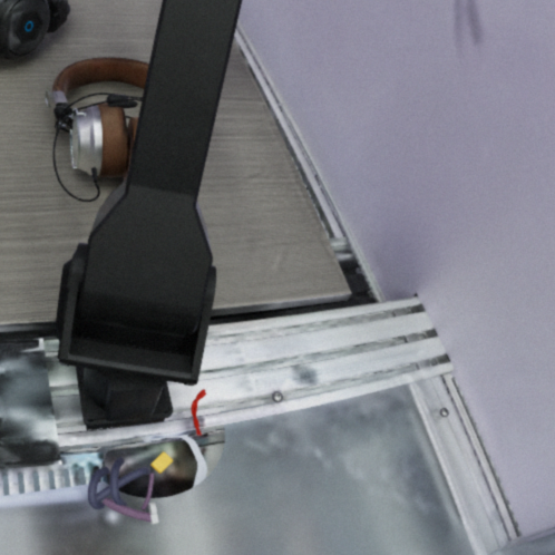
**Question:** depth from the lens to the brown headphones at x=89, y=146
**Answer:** 18.3in.

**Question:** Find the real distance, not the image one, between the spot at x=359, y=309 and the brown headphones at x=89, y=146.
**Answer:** 11.7in.

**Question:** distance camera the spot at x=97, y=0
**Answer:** 28.2in.

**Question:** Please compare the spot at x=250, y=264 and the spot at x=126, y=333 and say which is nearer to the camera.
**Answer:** The spot at x=126, y=333.

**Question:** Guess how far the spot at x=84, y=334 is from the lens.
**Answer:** 12.7in.

